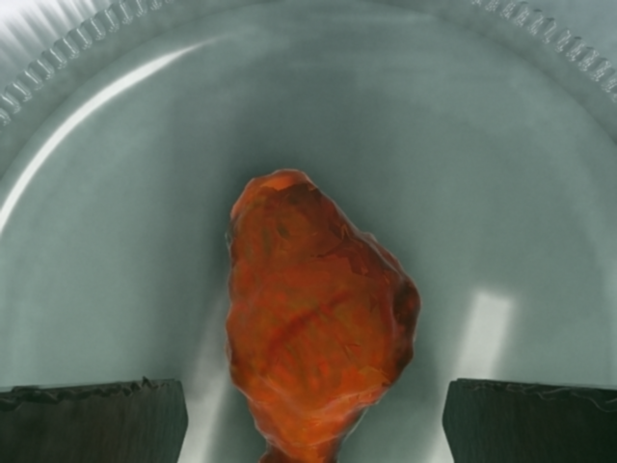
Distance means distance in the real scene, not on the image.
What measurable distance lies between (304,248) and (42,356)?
0.220ft

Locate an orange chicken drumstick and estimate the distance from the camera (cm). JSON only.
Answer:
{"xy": [306, 372], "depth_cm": 7.0}

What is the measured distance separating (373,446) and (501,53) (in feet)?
0.29

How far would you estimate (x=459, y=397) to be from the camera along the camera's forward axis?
86 mm

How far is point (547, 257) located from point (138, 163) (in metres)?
0.09

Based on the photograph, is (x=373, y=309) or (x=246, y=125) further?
(x=246, y=125)

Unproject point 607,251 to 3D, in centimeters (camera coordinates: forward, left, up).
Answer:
(10.2, -6.6, -0.4)

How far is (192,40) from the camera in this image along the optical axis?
101 mm

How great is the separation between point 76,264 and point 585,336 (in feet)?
0.37

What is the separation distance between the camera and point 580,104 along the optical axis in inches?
3.95

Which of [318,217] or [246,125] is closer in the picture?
[318,217]

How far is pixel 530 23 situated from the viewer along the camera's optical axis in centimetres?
9.5

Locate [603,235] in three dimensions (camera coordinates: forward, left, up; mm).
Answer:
(102, -65, -1)

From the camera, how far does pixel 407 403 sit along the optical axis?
0.333 feet

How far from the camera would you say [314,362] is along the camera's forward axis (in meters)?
0.07

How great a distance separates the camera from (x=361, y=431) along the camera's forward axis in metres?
0.10

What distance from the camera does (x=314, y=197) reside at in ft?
0.26

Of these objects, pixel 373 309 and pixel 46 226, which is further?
pixel 46 226
